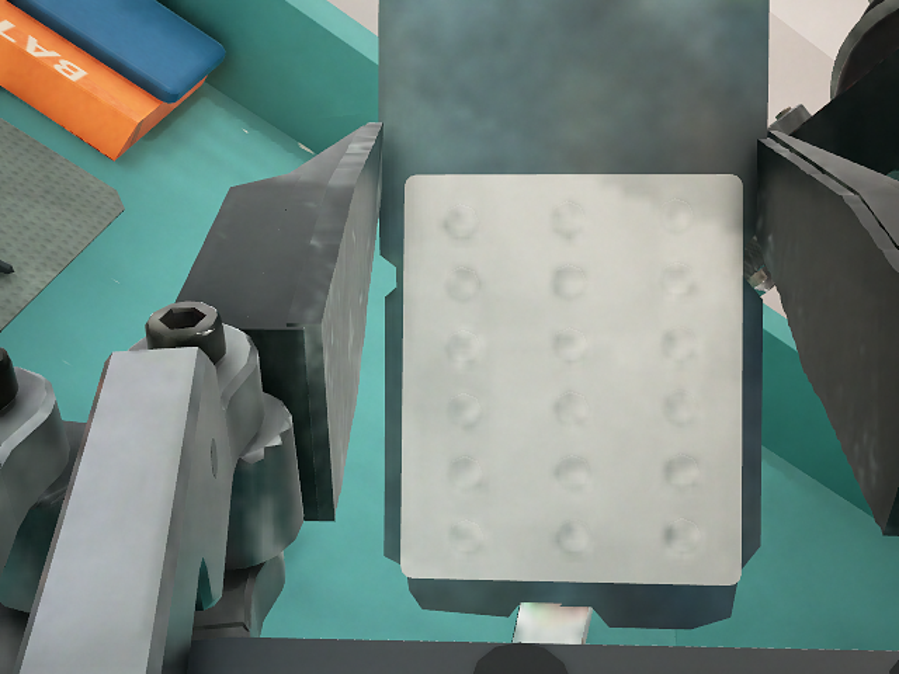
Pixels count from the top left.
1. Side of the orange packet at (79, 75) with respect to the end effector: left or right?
Left for the orange packet at (79, 75).
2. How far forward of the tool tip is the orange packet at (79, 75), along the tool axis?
It's 0.313 m.
